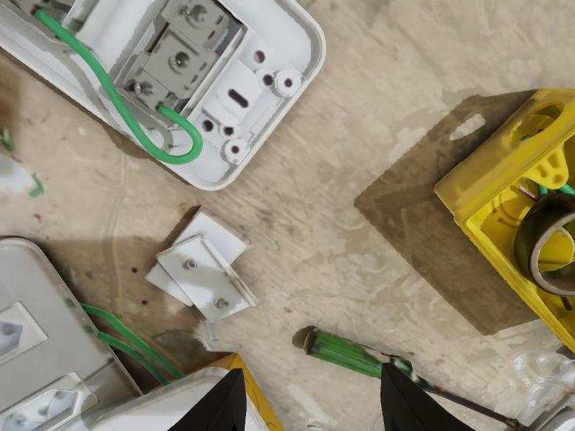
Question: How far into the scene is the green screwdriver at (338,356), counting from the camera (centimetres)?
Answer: 19.3 cm.

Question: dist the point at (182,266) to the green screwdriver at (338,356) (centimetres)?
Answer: 9.0 cm.

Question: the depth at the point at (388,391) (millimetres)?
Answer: 97 mm.

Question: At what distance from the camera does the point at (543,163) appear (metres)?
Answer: 0.122 m.

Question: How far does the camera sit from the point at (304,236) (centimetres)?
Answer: 18.5 cm.

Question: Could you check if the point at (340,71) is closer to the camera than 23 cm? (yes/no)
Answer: Yes.

